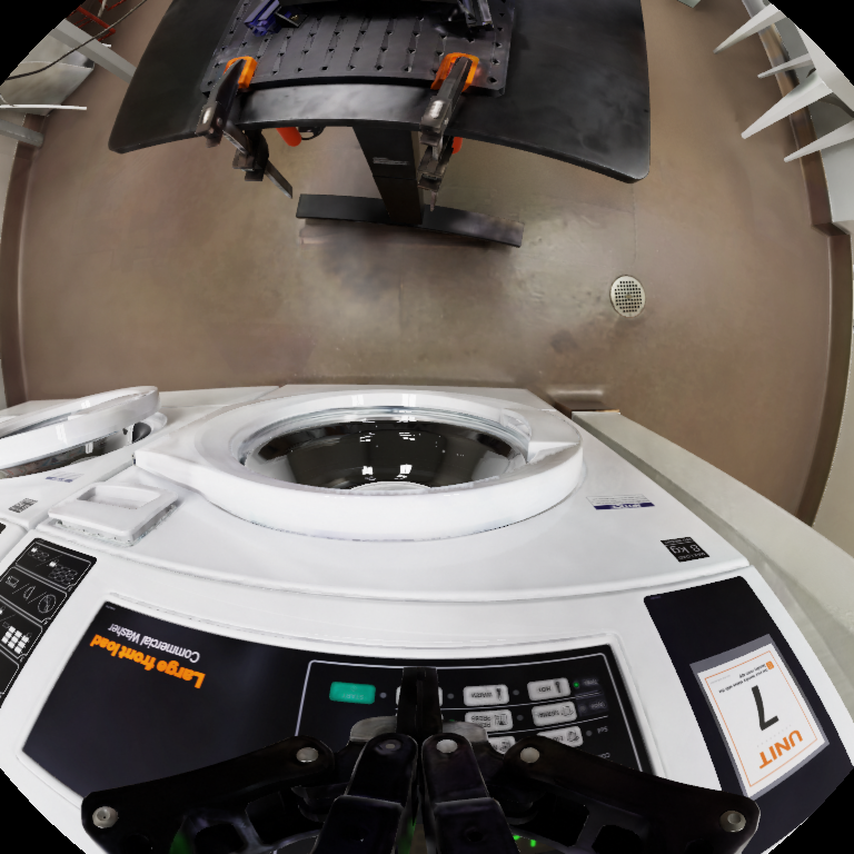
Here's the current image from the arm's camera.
how far is the point at (x=447, y=130) away from the gripper tips
(Unit: cm) Round it.
38 cm
Check whether the hot button at (x=554, y=687) lies right of the TCP.
yes
does the gripper's pointing line pass within 4 cm of the normal button at (x=546, y=712)
no
